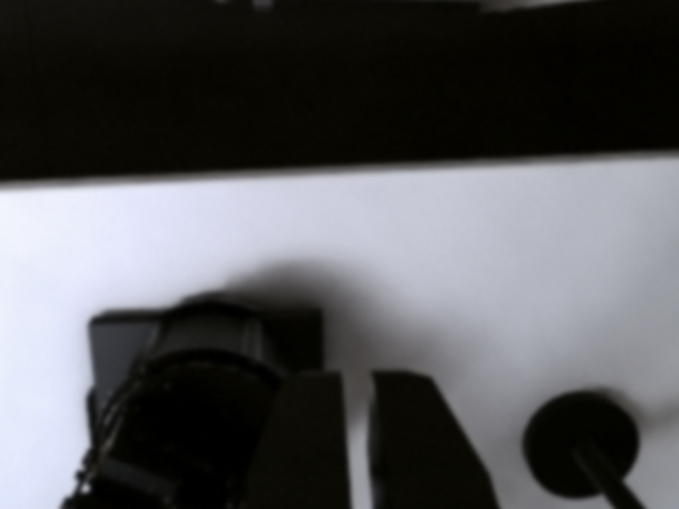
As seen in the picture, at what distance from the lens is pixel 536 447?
45.8 cm

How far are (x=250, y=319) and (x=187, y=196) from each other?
0.08 m

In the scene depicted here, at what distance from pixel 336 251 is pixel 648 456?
0.24 meters

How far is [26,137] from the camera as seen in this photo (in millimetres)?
820

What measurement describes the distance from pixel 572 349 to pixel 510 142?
46.2 centimetres

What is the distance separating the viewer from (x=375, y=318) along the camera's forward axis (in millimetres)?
438

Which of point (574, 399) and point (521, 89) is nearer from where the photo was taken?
point (574, 399)

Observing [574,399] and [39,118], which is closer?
[574,399]

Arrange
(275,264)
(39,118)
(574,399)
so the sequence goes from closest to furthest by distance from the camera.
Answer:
(275,264), (574,399), (39,118)

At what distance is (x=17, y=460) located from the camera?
0.44m

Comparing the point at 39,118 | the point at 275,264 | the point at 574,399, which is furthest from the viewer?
the point at 39,118

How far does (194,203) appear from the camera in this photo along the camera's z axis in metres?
0.41

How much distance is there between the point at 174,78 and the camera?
0.82 metres

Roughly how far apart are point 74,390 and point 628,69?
2.336 feet

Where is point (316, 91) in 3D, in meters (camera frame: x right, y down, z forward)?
(-0.027, -0.184, 0.836)

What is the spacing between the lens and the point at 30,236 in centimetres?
40.6

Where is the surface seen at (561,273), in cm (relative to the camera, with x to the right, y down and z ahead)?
(13.1, 1.2, 44.1)

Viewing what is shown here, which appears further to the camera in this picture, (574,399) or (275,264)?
(574,399)

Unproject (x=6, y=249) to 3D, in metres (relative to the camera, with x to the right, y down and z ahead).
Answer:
(-0.187, -0.003, 0.407)

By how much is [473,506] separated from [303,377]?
43 millimetres

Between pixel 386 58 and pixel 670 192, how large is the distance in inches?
18.18

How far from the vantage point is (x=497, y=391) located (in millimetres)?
459

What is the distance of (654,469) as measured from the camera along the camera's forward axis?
0.48m
